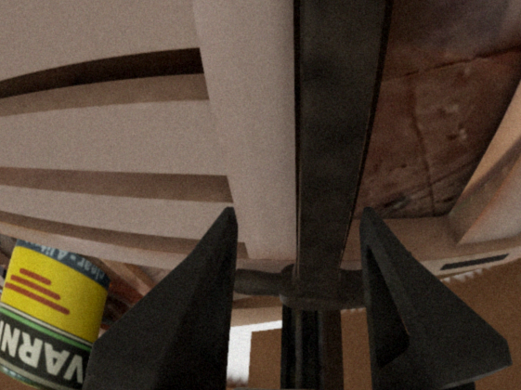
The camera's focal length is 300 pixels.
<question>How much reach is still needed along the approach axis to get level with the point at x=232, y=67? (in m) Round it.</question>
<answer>About 0.02 m.</answer>
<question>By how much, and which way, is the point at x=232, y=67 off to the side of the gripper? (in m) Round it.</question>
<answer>0.02 m to the left.</answer>
